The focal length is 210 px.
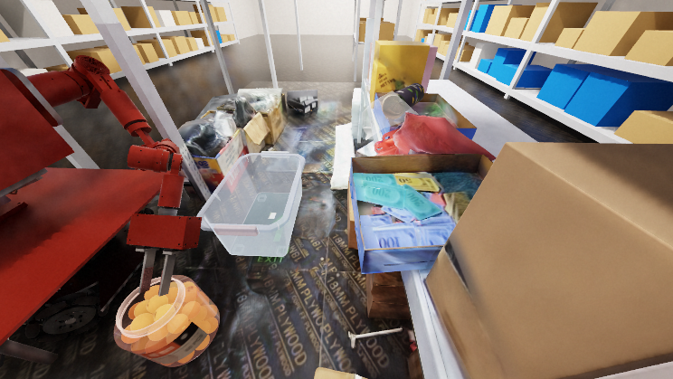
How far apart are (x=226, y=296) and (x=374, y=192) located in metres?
0.644

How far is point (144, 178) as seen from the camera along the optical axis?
2.531ft

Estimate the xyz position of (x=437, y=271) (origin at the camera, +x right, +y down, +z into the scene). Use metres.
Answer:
(0.133, 0.108, 0.276)

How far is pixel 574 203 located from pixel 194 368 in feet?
2.720

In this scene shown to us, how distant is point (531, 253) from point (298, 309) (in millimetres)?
677

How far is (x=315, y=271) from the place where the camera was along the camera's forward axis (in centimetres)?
77.3

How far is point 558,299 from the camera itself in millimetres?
137

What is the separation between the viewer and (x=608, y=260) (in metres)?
0.112

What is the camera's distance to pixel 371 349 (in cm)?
59.8

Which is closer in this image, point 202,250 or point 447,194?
point 447,194

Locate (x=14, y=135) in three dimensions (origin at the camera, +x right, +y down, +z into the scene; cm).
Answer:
(-75.8, -12.9, 50.0)

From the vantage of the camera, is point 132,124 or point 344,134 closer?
point 132,124

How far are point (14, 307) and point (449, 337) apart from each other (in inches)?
32.52

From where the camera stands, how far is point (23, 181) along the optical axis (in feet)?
1.711

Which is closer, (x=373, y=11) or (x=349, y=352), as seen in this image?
(x=349, y=352)

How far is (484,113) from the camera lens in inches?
31.86

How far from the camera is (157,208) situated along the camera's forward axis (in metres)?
1.015
